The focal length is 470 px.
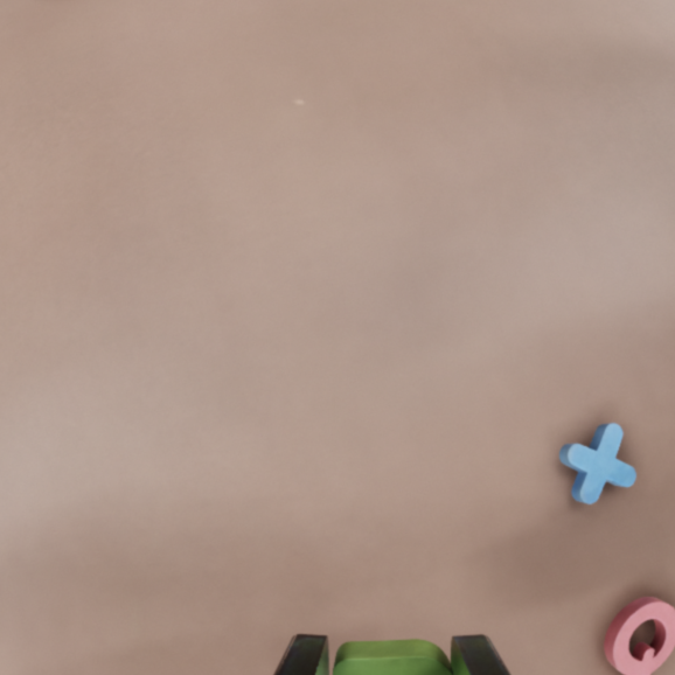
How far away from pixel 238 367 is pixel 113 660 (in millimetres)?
129

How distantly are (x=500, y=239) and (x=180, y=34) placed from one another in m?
0.19

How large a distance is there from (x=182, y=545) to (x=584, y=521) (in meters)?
0.15

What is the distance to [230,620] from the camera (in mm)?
144

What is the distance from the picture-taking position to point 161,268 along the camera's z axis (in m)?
0.17

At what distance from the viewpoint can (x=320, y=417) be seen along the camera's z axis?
0.16 meters

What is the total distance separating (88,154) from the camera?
0.19m

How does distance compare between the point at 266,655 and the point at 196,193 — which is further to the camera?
the point at 196,193

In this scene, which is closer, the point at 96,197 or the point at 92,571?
the point at 92,571

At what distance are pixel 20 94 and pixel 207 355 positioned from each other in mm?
207

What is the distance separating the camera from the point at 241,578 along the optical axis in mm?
148

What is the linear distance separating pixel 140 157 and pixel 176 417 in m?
0.12

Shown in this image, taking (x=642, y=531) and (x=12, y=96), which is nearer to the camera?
(x=642, y=531)

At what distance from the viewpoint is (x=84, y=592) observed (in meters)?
0.15

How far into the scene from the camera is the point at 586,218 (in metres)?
0.17

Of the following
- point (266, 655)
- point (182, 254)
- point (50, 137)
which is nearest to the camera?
point (266, 655)

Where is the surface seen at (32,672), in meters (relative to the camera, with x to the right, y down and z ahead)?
(-0.140, 0.140, 0.140)

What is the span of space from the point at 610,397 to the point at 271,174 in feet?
0.51

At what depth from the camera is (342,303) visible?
0.549ft

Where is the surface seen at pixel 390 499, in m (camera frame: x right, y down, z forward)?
(0.018, 0.054, 0.151)

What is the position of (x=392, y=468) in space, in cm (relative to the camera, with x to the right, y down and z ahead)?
(1.8, 4.4, 15.4)

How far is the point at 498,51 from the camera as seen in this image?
193mm

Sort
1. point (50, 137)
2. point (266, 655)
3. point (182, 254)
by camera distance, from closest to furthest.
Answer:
point (266, 655) → point (182, 254) → point (50, 137)
